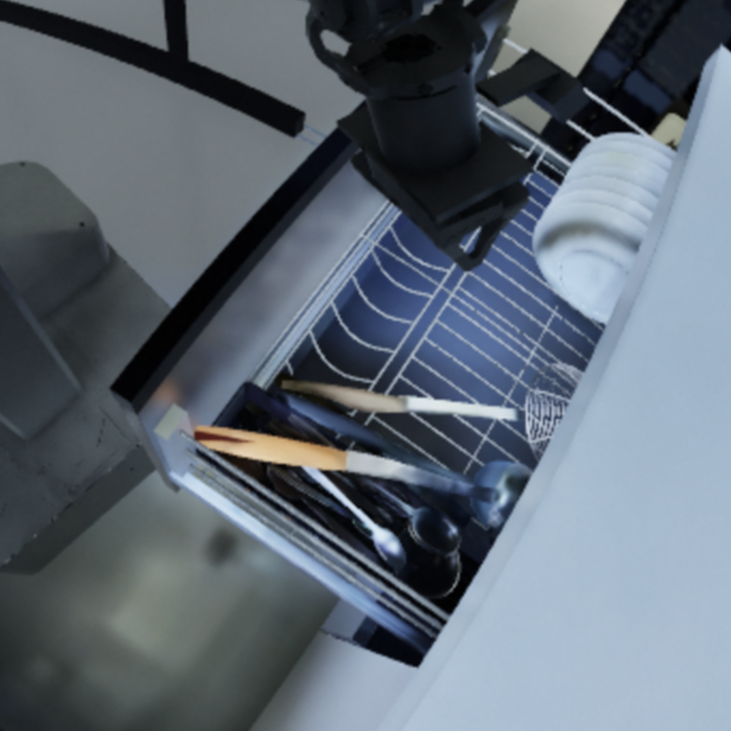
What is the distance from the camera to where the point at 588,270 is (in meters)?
0.709

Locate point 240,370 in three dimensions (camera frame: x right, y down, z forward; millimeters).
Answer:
(-130, 4, 636)

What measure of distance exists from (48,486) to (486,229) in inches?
28.68

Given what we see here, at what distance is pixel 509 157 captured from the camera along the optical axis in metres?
0.325

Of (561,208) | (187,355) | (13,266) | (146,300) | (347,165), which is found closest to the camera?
(187,355)

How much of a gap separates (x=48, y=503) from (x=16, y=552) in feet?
0.292

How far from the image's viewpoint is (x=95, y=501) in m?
0.883

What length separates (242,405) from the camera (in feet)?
2.054

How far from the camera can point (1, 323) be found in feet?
1.909

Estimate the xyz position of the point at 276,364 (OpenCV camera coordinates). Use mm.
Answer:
(-103, -2, 717)

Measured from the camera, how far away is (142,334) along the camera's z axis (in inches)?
36.18

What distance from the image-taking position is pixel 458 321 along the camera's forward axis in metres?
0.791

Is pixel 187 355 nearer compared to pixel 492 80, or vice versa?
pixel 492 80

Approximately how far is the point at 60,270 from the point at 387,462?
0.601 m

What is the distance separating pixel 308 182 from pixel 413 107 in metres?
0.196

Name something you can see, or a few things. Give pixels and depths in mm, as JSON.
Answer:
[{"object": "wire skimmer", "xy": [396, 405], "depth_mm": 626}]

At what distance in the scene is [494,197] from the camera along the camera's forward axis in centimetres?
34.2

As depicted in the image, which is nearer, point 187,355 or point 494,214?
point 494,214
